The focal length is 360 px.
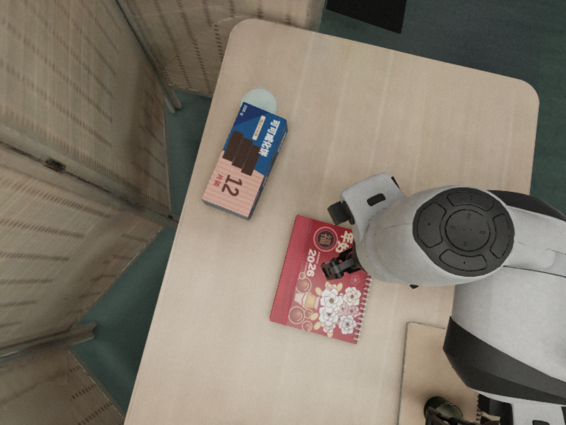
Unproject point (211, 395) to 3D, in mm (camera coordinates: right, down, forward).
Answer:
(-131, 338, 670)

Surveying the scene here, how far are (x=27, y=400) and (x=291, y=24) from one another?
42.18 inches

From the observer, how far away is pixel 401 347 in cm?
69.7

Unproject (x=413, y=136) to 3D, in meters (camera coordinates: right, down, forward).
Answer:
(0.278, -0.160, 0.771)

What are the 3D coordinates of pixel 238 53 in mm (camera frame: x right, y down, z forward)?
(-97, -345, 787)

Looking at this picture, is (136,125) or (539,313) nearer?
(539,313)

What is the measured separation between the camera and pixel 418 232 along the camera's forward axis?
0.927ft

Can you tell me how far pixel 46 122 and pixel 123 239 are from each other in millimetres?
489

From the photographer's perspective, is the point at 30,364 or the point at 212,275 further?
the point at 30,364

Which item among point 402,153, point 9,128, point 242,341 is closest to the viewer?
point 9,128

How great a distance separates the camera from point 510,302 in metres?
0.302

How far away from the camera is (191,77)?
1.198 metres

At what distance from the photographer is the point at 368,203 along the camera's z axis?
421mm

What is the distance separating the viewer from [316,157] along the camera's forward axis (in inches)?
29.71

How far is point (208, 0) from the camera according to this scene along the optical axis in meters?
0.825

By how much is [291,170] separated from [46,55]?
1.518 ft

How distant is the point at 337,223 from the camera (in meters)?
0.455

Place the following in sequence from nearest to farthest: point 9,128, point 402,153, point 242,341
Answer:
point 9,128, point 242,341, point 402,153

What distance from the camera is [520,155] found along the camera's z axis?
77.3 centimetres

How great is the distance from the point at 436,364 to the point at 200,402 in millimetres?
445

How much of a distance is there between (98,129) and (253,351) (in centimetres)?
54.6

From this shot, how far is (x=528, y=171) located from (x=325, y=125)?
1.448ft

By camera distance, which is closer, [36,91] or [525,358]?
[525,358]
